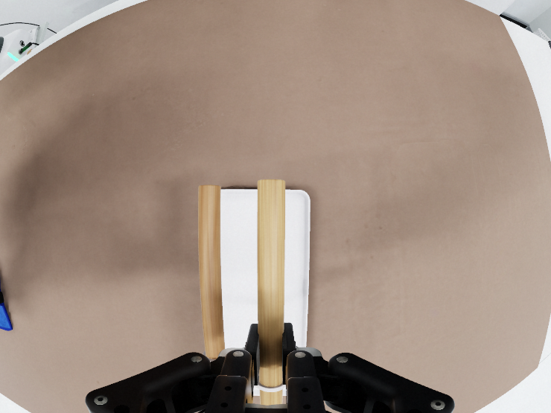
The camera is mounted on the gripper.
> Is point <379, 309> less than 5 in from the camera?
No
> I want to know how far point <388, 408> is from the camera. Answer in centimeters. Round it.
Somewhere near 8 cm.
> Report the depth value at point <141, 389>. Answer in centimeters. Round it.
7 cm, roughly.
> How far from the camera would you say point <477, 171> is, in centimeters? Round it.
Point <477, 171> sits about 27 cm away.
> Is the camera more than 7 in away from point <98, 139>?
Yes
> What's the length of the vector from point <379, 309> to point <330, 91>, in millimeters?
266 mm
